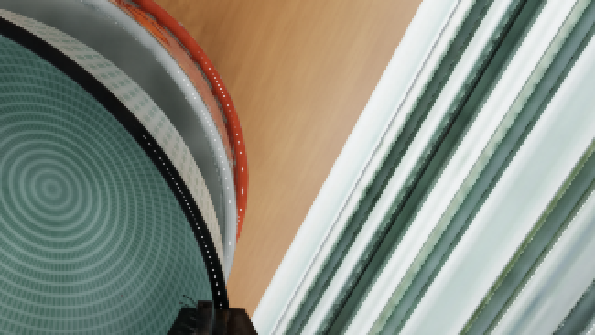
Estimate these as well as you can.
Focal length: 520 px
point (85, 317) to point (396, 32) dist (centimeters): 13.2
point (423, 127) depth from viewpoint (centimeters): 20.3
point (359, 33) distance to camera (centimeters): 18.1
